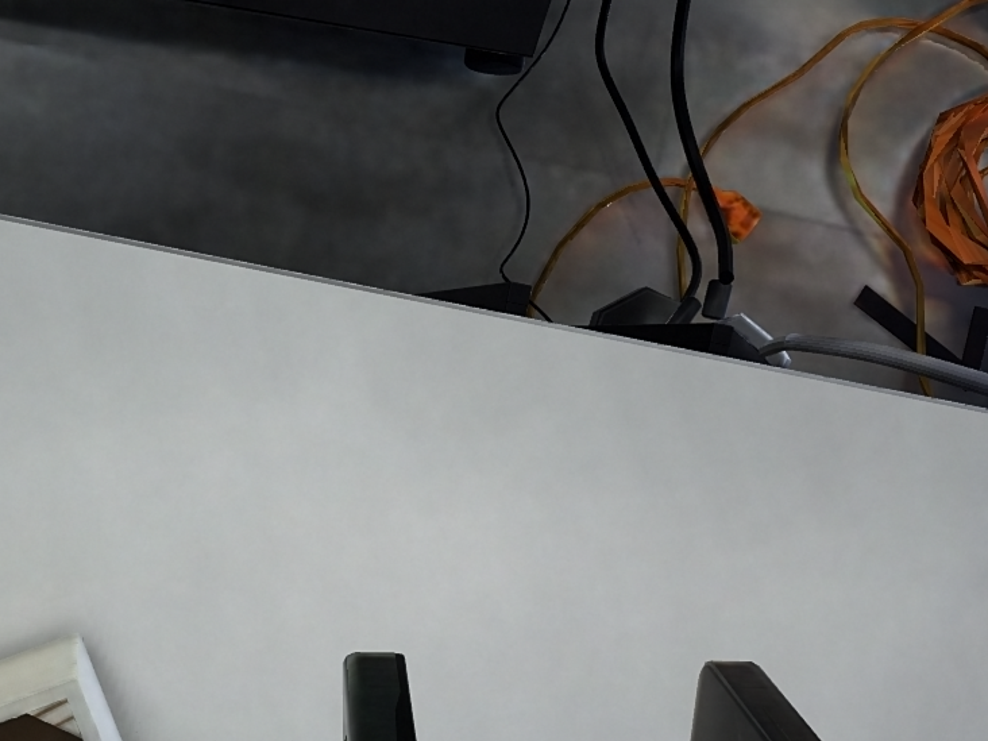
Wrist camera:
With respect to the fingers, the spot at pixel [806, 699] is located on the right.
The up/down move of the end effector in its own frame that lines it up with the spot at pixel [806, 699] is 14 centimetres down.
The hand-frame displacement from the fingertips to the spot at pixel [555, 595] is 6 centimetres right, 9 centimetres down and 29 centimetres forward.
